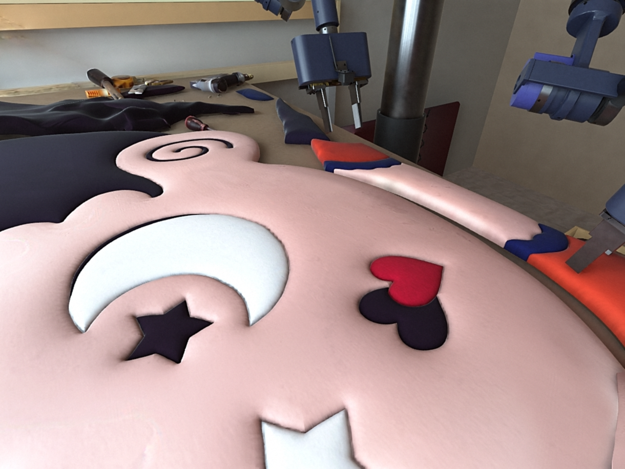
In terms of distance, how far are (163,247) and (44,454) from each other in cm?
24.5

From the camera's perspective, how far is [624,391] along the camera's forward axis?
0.975ft

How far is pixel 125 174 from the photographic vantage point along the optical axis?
2.090 ft

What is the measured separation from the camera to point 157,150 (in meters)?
0.739

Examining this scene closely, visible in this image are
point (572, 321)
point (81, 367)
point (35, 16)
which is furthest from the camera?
point (35, 16)

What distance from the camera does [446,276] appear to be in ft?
1.404

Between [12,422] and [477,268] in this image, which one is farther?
[477,268]

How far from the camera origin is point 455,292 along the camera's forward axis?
400mm

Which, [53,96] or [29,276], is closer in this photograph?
[29,276]

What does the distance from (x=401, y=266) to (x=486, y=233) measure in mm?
175

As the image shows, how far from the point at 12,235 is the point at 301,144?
55.6cm

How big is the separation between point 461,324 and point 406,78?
88.2 cm

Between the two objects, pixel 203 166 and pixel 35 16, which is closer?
pixel 203 166

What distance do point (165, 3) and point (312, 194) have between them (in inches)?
45.80

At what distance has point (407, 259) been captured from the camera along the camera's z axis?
0.451 m

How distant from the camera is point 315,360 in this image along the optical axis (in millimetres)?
321

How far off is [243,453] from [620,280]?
0.451 meters

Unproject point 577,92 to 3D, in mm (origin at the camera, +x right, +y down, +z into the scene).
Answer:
(395, -211, 529)

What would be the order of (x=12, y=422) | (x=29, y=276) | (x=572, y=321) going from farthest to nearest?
(x=29, y=276), (x=572, y=321), (x=12, y=422)

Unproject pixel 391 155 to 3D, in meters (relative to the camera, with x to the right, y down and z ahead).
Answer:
(0.176, -0.177, 0.793)

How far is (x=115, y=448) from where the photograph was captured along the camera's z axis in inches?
10.16

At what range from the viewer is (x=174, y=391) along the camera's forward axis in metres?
0.295

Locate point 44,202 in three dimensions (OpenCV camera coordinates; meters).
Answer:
(-0.411, -0.048, 0.544)
